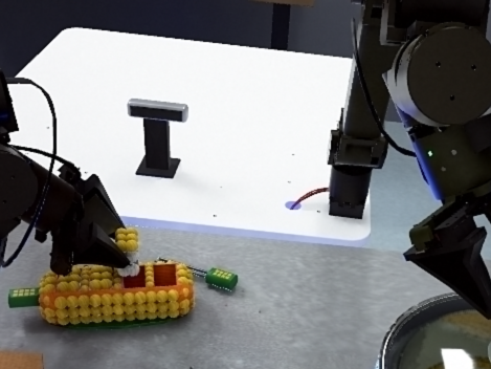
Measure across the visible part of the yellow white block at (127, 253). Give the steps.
Real size: about 5.2 cm
Opposite edges: (126, 229), (128, 275)
Size in the image = sqrt((128 - 126)^2 + (275 - 229)^2) = 46 px
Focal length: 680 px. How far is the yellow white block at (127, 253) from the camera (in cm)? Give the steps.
Depth = focal length * real size / size in the image = 680 * 5.2 / 46 = 76.9 cm
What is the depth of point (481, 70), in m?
0.438
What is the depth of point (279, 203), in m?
1.042
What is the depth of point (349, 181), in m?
0.989
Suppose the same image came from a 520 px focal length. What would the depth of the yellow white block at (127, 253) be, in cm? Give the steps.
Depth = focal length * real size / size in the image = 520 * 5.2 / 46 = 58.8 cm
